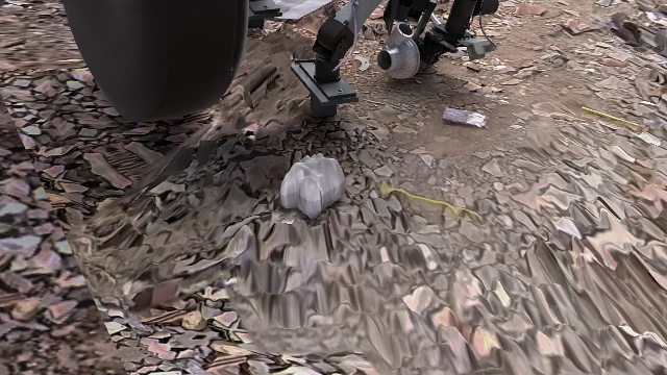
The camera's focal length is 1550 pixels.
What's the distance to the spot at pixel column 323, row 304 from the camera position?

3.24 metres

Would you say the small flat rectangular scrap at pixel column 459, row 118 or the spot at pixel column 439, row 373 is farther from the camera?

The small flat rectangular scrap at pixel column 459, row 118

Which sits further from the lens, the spot at pixel column 484, row 255 or the spot at pixel column 498, row 119?

The spot at pixel column 498, row 119

Estimate the distance from the camera to the spot at pixel column 636, row 296.

3.27 metres

Find the depth of the spot at pixel column 357, row 258.

3.36 metres

